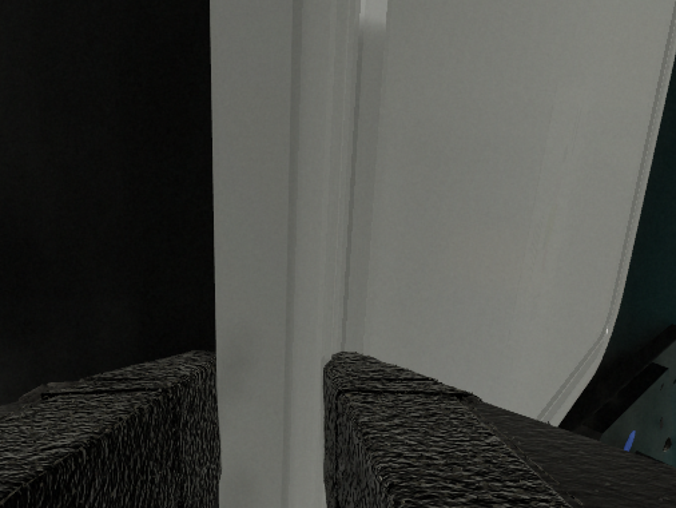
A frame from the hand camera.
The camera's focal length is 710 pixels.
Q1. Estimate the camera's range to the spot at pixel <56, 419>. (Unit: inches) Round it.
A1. Around 2 inches.

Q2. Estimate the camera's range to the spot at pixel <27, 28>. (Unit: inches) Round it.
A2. Around 3 inches.

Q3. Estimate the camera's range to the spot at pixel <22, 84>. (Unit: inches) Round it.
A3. Around 3 inches.

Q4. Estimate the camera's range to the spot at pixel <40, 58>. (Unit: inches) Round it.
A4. Around 3 inches.

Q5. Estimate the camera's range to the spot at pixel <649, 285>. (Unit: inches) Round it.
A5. Around 13 inches.

